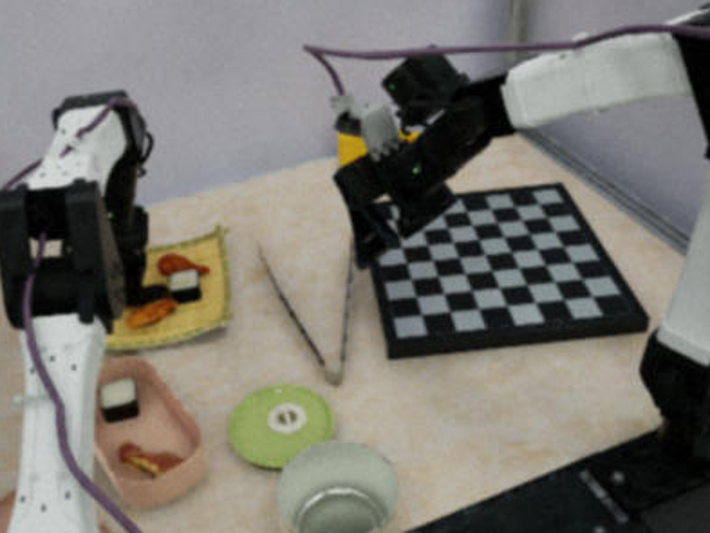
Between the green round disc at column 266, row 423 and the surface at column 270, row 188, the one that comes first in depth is the green round disc at column 266, row 423.
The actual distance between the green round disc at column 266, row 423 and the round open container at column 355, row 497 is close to 14 cm.
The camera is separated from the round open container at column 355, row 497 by 81 cm.
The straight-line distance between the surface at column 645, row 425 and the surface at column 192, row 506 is 49 cm.
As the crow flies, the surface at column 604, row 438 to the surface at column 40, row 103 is 89 cm.
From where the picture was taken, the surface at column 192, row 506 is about 82 cm away.
